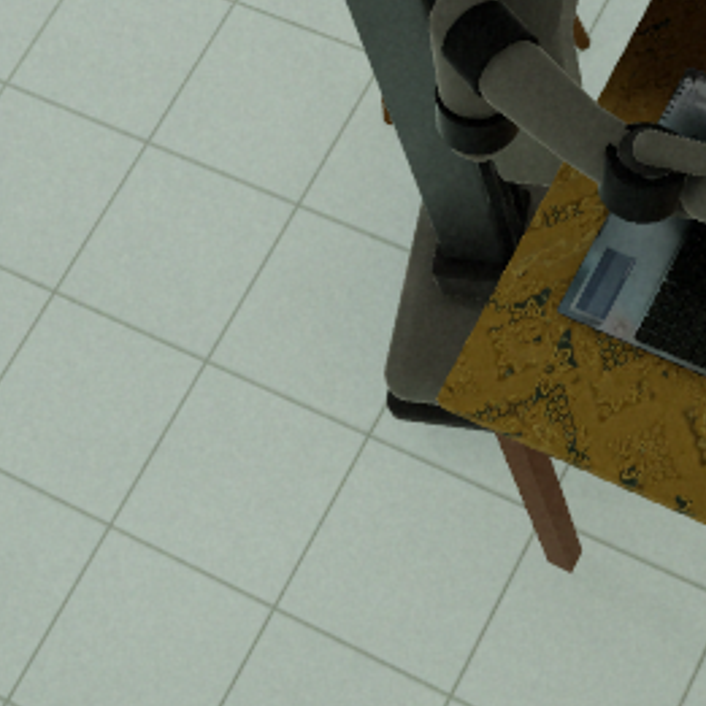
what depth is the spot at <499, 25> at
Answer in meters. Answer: approx. 1.9 metres
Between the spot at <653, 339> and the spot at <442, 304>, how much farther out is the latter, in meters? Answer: approx. 0.7 metres
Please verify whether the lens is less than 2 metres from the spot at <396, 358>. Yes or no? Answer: no
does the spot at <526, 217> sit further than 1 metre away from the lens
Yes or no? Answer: yes
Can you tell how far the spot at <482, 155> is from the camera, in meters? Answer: approx. 2.1 metres
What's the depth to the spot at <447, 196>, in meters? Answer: approx. 2.6 metres
